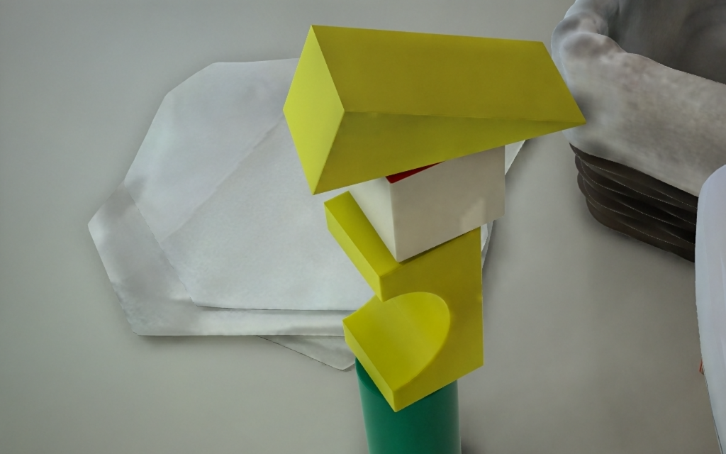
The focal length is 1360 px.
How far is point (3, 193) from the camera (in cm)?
51.8
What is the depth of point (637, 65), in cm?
40.9
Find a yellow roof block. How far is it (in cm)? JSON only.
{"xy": [400, 123], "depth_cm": 29.2}
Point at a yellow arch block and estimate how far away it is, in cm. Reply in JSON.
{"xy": [411, 332], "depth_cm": 36.9}
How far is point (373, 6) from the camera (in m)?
0.57
